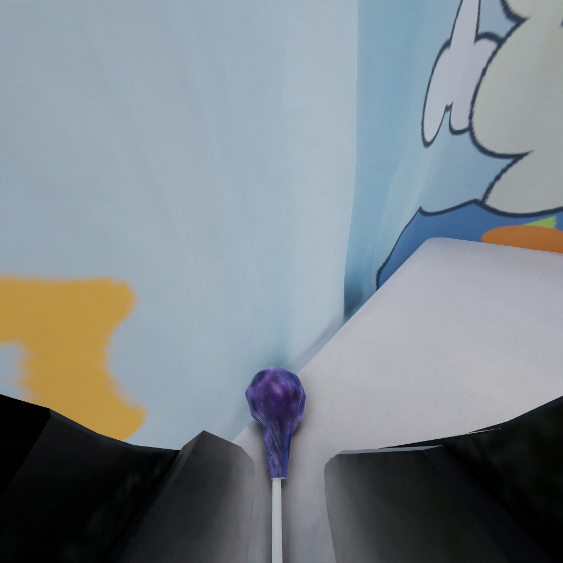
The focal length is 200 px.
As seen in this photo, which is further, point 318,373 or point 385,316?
point 385,316

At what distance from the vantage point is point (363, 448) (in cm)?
8.9

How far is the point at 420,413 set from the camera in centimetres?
9.8

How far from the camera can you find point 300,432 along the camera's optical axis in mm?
96

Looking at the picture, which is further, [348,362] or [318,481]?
[348,362]

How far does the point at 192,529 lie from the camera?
0.021m

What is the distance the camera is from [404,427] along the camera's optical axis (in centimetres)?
9.3

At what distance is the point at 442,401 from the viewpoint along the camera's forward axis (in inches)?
3.97

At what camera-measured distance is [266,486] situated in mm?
82

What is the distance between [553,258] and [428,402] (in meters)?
0.229

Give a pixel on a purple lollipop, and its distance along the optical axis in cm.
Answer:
[266,393], 8.9 cm

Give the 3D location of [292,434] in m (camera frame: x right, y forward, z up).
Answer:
(0.005, 0.096, -0.072)

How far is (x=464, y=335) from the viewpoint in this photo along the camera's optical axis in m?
0.132

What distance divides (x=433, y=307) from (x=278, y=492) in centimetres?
15.6

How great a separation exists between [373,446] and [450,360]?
0.230 feet

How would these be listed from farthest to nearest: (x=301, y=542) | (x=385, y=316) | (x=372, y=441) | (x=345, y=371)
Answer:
(x=385, y=316)
(x=345, y=371)
(x=372, y=441)
(x=301, y=542)

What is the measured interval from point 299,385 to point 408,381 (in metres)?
0.063

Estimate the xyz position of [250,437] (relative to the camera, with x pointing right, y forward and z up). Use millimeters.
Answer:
(-14, 96, -74)
